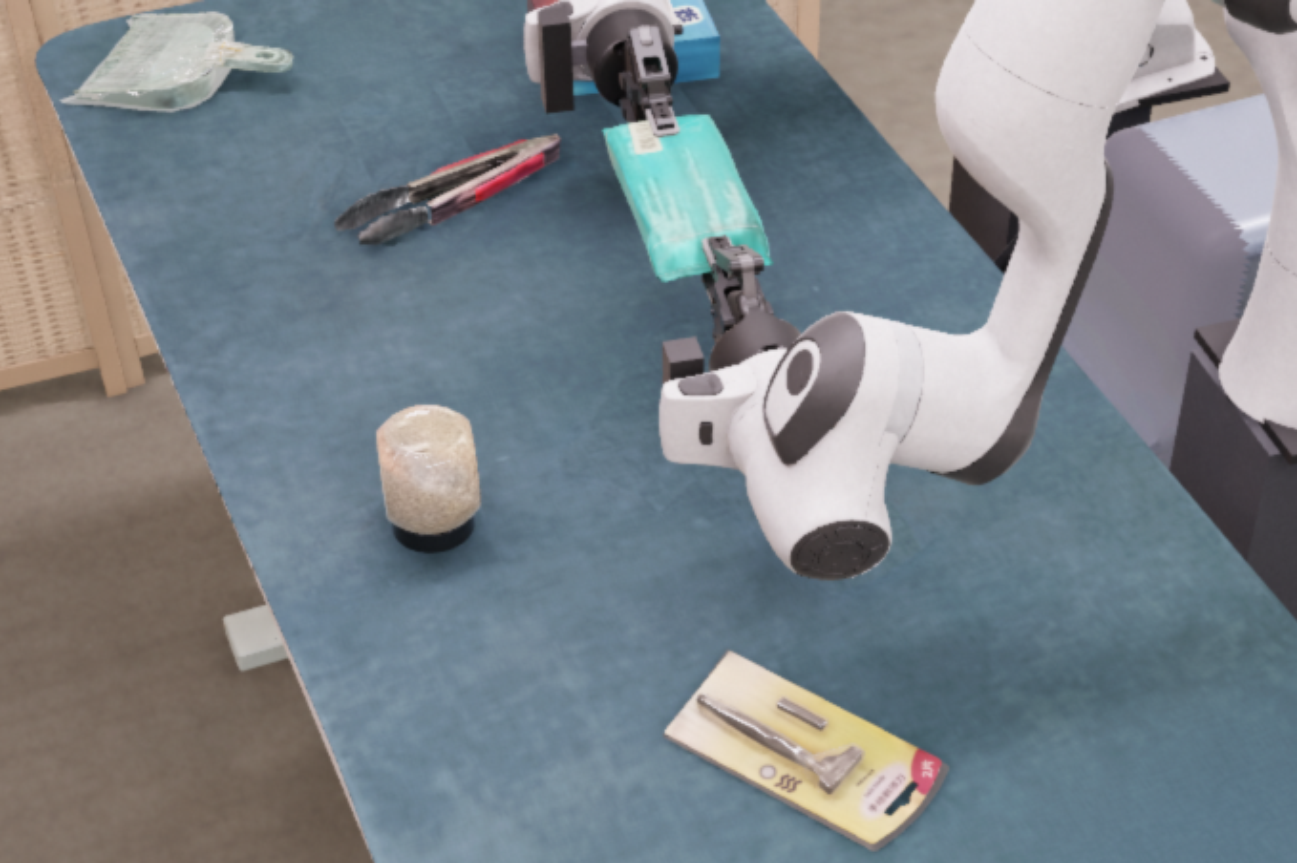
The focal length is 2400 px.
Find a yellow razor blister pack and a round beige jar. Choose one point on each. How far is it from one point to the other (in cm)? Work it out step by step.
Yellow razor blister pack: pixel (751, 718), depth ≈ 170.3 cm
Round beige jar: pixel (444, 470), depth ≈ 179.5 cm
Offset across the image ≈ 28.7 cm
Depth offset = 179.5 - 170.3 = 9.2 cm
Total distance = sqrt(offset across the image^2 + depth offset^2) = sqrt(28.7^2 + 9.2^2) = 30.1 cm
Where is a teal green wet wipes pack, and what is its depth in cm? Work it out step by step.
Location: (692, 180)
Opposite edges: (634, 217), (739, 176)
Size in pixels = sqrt((739 - 634)^2 + (217 - 176)^2) = 113 px
Physical size ≈ 9.3 cm
Distance from the camera = focal length * physical size / size in pixels = 2400 * 9.3 / 113 = 197.5 cm
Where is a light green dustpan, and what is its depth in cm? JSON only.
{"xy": [134, 79], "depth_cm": 231.0}
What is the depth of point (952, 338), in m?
1.645
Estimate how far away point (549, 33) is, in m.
2.054
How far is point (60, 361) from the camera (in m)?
3.096
